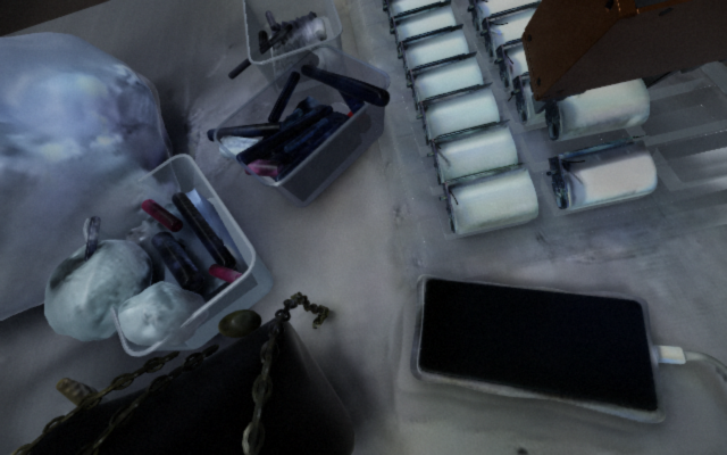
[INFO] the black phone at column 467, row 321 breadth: 0.077 m
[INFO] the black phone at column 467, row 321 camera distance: 0.251 m
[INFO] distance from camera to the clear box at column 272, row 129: 0.338 m
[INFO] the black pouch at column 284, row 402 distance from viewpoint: 0.172 m
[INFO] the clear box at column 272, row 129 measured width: 0.159 m
